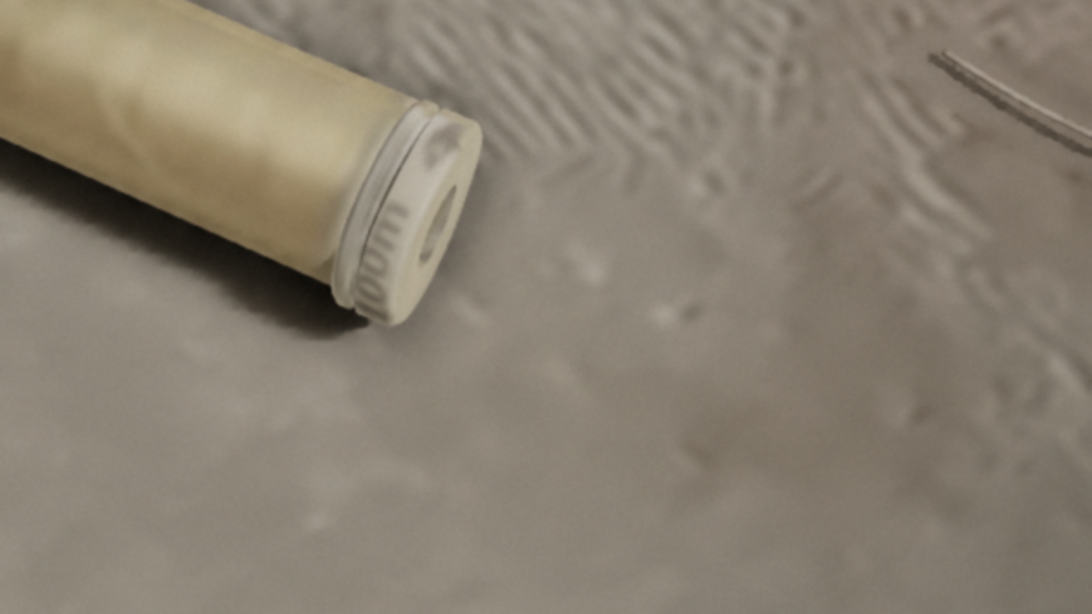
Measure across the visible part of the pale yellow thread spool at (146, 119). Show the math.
Real size ≈ 1.6 cm
Edge pixels: (115, 188), (198, 5)
Size in pixels = √((198 - 115)² + (188 - 5)²) = 201 px
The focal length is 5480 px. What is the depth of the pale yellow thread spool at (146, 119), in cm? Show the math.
Depth = focal length · real size / size in pixels = 5480 · 1.6 / 201 = 43.6 cm
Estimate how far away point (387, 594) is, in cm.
44.0
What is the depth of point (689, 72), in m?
0.455
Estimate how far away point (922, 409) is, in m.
0.441
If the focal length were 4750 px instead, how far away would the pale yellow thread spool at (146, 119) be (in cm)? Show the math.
Depth = focal length · real size / size in pixels = 4750 · 1.6 / 201 = 37.8 cm
